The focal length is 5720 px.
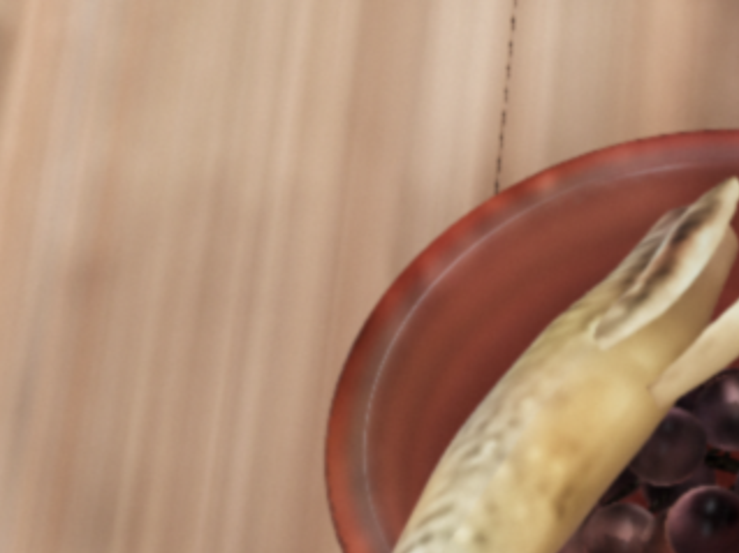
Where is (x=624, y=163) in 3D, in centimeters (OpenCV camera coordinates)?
(5.9, -2.6, 131.5)

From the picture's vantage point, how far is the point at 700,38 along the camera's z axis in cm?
142.1

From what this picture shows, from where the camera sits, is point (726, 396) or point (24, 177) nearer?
point (726, 396)

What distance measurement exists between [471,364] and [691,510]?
0.10 meters

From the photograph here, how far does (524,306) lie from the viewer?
4.325 feet

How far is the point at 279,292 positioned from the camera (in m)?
1.40

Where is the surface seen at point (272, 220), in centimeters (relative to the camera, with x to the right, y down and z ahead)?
(-2.4, -1.4, 141.0)

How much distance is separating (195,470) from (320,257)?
6.8cm

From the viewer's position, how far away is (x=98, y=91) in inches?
56.97

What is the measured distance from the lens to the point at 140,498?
1363 millimetres

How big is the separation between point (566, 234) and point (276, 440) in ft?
0.32

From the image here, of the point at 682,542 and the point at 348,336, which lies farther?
the point at 348,336

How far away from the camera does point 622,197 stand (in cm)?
131.5

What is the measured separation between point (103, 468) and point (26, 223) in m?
0.08

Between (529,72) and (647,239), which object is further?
(529,72)

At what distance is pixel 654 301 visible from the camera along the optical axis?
4.126 ft

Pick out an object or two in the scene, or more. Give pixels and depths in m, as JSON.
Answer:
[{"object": "yellow banana", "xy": [469, 500], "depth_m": 1.228}, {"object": "dark purple grapes", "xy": [705, 524], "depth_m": 1.225}]

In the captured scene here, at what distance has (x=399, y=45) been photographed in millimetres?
1438
